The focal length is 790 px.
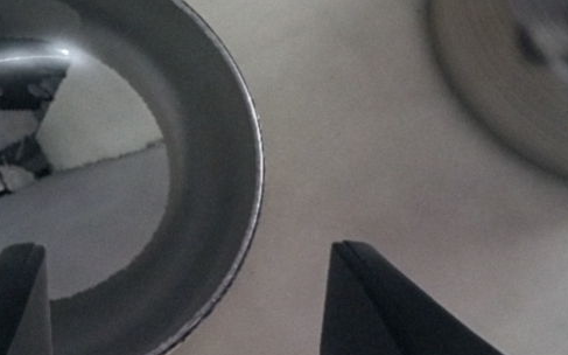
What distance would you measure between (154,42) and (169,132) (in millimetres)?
30

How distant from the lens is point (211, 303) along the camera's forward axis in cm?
20.1

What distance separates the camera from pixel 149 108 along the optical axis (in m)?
0.26

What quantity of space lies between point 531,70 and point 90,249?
0.18 m

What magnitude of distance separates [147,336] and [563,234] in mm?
183

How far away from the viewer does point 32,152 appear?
0.26m

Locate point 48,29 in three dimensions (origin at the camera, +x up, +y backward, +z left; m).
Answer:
(0.049, -0.256, 0.079)

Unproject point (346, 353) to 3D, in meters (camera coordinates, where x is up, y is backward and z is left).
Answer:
(-0.024, -0.111, -0.009)

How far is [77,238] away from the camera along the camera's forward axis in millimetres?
255

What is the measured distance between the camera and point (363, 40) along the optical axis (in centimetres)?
33.7

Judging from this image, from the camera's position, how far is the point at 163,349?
19.2cm

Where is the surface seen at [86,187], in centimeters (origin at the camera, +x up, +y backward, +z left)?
(-0.3, -26.2, 6.7)

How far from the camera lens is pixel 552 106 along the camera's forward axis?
0.31 meters

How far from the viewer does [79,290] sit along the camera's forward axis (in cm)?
24.4

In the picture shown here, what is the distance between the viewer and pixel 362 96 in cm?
32.5
